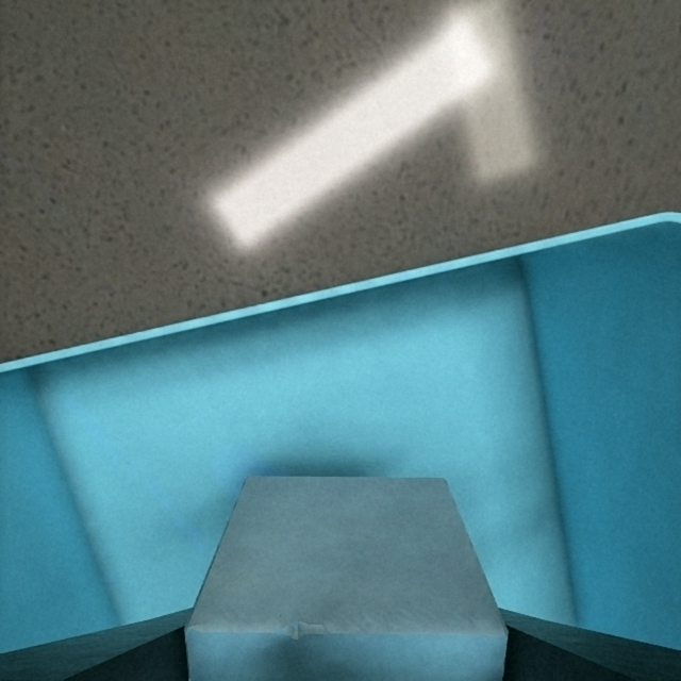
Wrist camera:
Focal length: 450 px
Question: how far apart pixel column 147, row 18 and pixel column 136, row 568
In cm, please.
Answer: 25.1

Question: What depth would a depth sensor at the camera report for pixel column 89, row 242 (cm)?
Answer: 20.2

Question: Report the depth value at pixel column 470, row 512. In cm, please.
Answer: 22.0

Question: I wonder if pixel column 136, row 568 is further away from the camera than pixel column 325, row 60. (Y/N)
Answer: Y

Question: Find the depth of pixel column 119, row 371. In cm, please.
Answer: 20.9

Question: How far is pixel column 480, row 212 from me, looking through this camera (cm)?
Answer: 19.7

